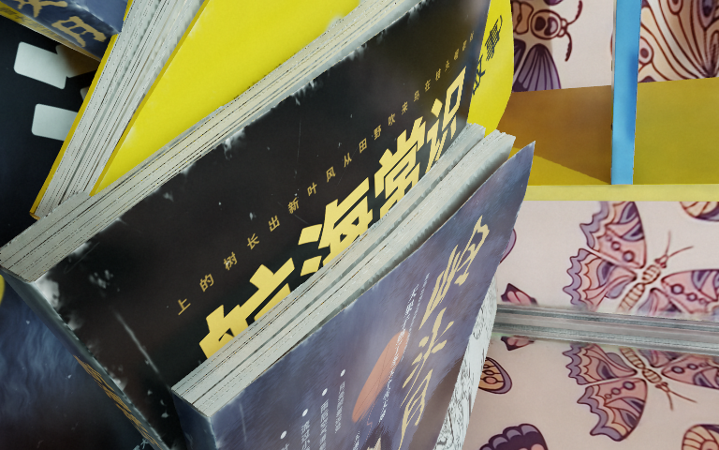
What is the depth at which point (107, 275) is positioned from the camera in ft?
0.265

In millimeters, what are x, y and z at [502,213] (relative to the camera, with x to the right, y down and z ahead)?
(51, -4, 194)

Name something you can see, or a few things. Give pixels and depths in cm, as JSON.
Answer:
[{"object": "dark blue book", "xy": [405, 343], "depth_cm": 17.5}, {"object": "black book", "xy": [242, 177], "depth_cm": 9.7}]

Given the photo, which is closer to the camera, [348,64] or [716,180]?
[348,64]

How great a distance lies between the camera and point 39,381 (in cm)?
11.6

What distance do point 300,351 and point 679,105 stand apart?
1.483 ft

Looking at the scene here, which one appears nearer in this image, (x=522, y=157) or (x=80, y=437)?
(x=80, y=437)

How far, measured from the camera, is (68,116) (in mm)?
120

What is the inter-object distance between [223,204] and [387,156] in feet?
0.171

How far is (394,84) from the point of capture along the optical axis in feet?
0.411

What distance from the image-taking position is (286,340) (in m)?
0.109

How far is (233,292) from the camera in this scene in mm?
105

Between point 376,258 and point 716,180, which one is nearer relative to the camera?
point 376,258

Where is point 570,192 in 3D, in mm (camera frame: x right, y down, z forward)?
(145, -22, 375)

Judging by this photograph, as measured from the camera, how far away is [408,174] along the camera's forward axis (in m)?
0.152

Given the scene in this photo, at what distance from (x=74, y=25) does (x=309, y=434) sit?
0.318ft

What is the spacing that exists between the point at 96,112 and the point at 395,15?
68 mm

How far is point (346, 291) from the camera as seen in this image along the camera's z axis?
0.122 m
